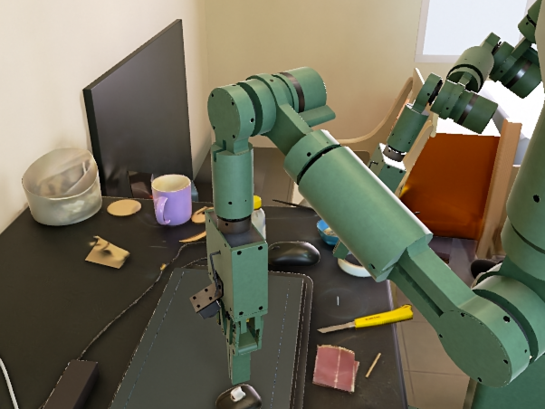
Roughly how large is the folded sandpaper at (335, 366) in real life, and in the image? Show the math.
Real span ≈ 6.5 cm
Opposite edges: (331, 387), (339, 346)
Span in the image = sqrt((339 - 331)^2 + (387 - 346)^2) = 42 px
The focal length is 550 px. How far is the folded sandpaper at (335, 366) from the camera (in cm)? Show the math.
Distance = focal length * real span / span in the image = 550 * 6.5 / 42 = 85.1 cm
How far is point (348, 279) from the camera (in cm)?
105.0
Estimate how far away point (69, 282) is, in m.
1.059
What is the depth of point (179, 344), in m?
0.838
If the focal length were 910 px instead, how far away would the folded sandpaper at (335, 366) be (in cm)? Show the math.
Distance = focal length * real span / span in the image = 910 * 6.5 / 42 = 140.8 cm
